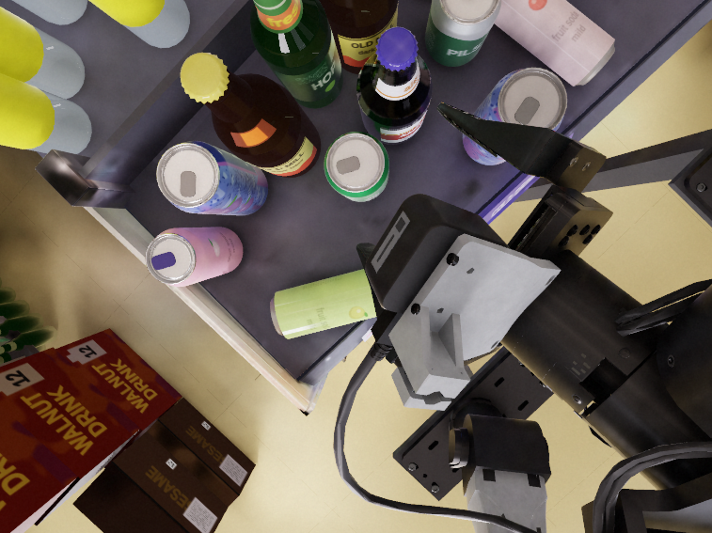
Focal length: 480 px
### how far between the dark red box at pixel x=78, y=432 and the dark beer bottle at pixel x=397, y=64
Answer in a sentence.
Between the dark red box at pixel x=78, y=432 and the dark beer bottle at pixel x=397, y=64, the distance is 1542 mm.

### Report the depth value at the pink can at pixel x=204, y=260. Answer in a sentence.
From the look of it, the pink can at pixel x=204, y=260 is 467 mm from the camera.

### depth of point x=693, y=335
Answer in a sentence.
From the look of it, point x=693, y=335 is 158 mm from the camera.

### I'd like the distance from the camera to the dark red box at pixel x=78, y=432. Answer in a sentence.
The dark red box at pixel x=78, y=432 lies at roughly 1448 mm from the camera.

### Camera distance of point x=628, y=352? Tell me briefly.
The range from the camera to point x=628, y=352 is 195 mm.

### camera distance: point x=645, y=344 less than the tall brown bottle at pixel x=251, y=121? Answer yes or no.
yes

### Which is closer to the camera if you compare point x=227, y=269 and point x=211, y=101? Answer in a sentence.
In the depth comparison of point x=227, y=269 and point x=211, y=101, the closer one is point x=211, y=101.

